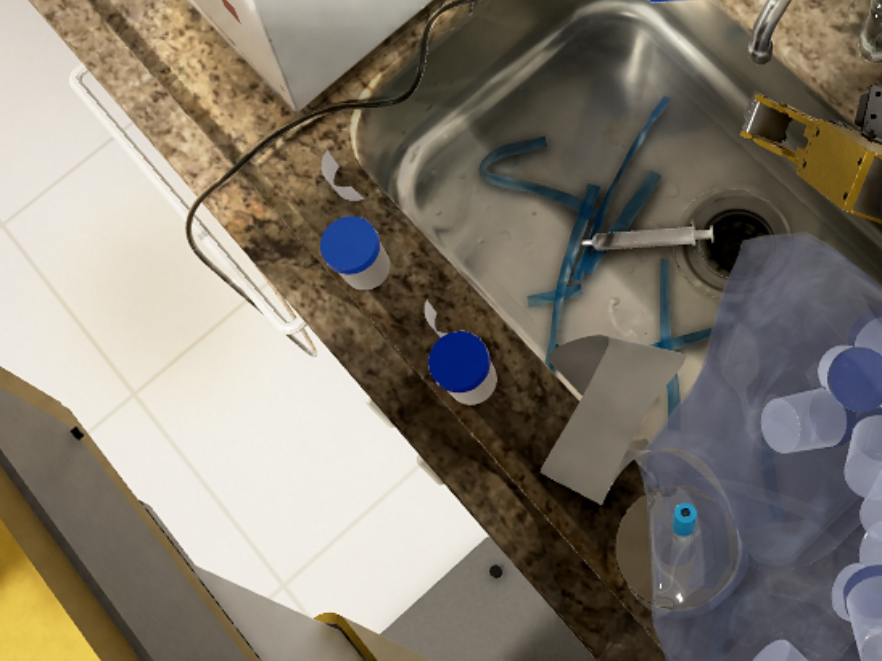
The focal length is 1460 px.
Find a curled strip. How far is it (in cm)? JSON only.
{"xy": [609, 367], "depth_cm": 111.4}
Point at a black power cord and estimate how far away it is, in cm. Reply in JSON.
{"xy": [280, 132], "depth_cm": 122.9}
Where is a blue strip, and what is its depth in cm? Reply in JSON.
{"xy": [581, 217], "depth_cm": 136.1}
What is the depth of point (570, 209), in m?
1.376
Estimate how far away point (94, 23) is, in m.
1.291
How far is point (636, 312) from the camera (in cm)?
132.9
